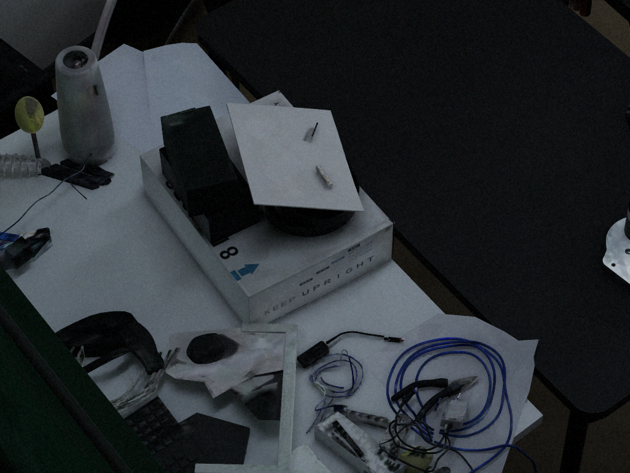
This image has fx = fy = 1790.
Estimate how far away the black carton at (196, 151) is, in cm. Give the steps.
Actual size: about 21.2 cm
Endpoints: (182, 110), (217, 210)
Apparent size = sqrt((217 - 182)^2 + (210 - 110)^2) = 106 px
Depth = focal length * actual size / apparent size = 1790 * 21.2 / 106 = 358.0 cm
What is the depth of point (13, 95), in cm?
416.1
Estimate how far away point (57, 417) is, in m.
2.711
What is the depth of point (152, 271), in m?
3.530
